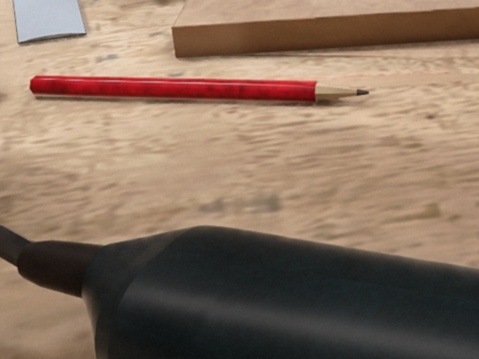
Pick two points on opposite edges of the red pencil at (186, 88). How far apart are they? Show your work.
Real size ≈ 16.0 cm
Edge pixels: (29, 86), (369, 92)
Size in the image = sqrt((369 - 29)^2 + (92 - 86)^2) = 340 px
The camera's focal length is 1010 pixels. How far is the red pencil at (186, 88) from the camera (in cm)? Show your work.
Depth = focal length * real size / size in the image = 1010 * 16.0 / 340 = 47.5 cm
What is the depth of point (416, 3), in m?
0.512
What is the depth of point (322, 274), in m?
0.226
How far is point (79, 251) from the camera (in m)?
0.257
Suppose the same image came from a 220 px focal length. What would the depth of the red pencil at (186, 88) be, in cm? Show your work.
Depth = focal length * real size / size in the image = 220 * 16.0 / 340 = 10.4 cm
